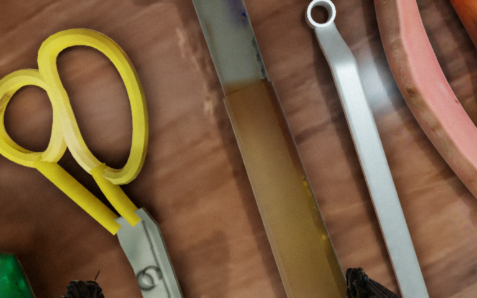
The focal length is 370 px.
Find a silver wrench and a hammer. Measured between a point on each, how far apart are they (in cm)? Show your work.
Silver wrench: pixel (389, 215), depth ≈ 19.0 cm
Hammer: pixel (245, 99), depth ≈ 16.8 cm
Difference across the image ≈ 9.3 cm
Depth difference = 19.0 - 16.8 = 2.2 cm
Straight-line distance = √(difference across the image² + depth difference²) = √(9.3² + 2.2²) = 9.6 cm
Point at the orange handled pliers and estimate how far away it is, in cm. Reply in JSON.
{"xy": [438, 102], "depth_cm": 17.9}
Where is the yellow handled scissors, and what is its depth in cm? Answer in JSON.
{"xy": [155, 257], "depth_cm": 19.3}
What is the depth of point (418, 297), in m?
0.195
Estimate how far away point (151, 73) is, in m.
0.197
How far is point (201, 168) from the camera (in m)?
0.199
